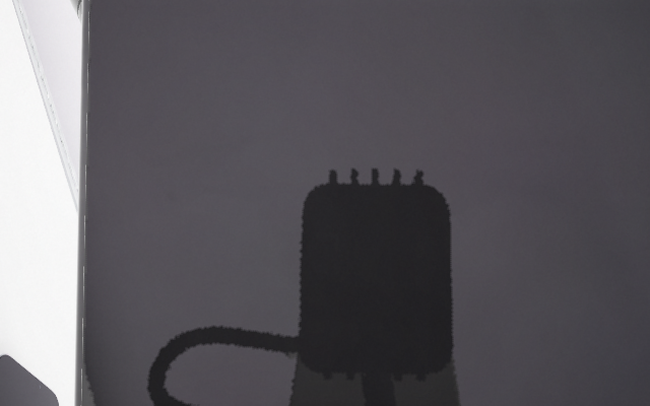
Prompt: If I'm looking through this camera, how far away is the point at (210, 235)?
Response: 92 millimeters

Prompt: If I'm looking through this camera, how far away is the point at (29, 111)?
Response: 633 millimeters

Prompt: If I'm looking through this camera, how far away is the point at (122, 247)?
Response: 92 millimeters

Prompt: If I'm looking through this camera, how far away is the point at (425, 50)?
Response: 91 millimeters

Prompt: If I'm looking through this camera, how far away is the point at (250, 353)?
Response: 90 millimeters

